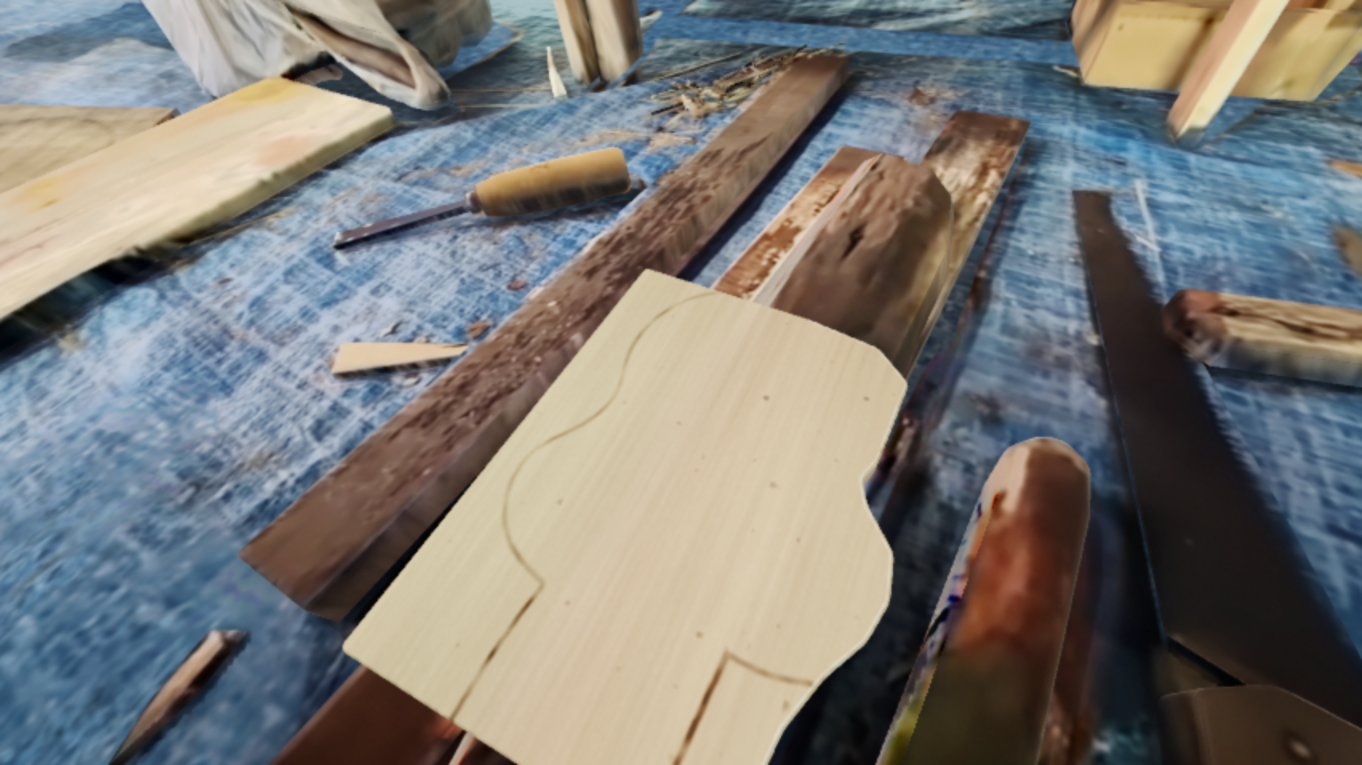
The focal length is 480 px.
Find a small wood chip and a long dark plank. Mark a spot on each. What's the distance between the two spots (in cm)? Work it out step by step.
Small wood chip: pixel (151, 719), depth ≈ 18.3 cm
Long dark plank: pixel (437, 421), depth ≈ 24.1 cm
Offset across the image ≈ 13.6 cm
Depth offset = 24.1 - 18.3 = 5.8 cm
Straight-line distance = √(offset across the image² + depth offset²) = √(13.6² + 5.8²) = 14.8 cm
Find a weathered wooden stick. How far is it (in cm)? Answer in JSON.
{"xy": [1226, 328], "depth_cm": 25.4}
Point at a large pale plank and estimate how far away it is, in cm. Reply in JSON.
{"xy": [154, 188], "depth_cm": 38.2}
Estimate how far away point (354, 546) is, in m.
0.204
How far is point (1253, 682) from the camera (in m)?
0.173
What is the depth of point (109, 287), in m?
0.341
